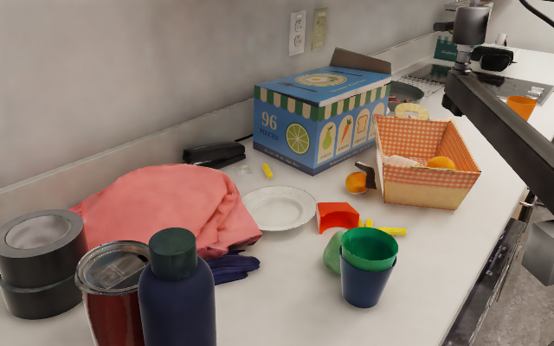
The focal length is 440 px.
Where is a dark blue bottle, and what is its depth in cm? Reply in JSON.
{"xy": [181, 297], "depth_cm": 39.1}
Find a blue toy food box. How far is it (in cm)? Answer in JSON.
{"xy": [334, 98], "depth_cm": 93.9}
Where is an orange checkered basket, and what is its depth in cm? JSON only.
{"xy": [421, 138], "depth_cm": 105.5}
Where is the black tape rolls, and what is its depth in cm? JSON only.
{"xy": [41, 300], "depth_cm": 58.1}
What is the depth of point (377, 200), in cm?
90.4
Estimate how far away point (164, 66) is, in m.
0.880
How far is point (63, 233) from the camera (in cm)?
64.9
